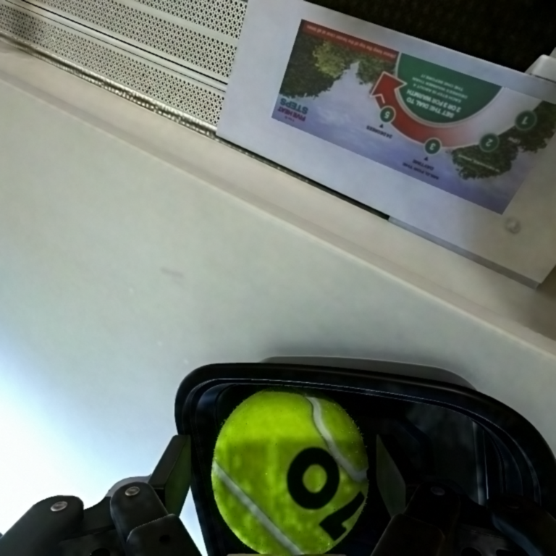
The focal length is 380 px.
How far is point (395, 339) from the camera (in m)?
0.166
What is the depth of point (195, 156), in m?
0.291
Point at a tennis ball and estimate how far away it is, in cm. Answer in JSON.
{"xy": [265, 491], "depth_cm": 13.4}
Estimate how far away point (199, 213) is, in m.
0.189
